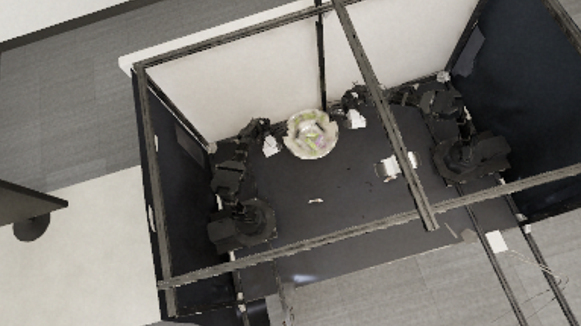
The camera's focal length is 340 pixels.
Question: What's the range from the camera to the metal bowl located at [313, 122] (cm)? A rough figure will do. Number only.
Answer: 163

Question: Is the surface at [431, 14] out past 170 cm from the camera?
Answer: nope

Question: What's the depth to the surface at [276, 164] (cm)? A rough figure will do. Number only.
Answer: 160

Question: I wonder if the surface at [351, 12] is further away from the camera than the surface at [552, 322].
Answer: nope

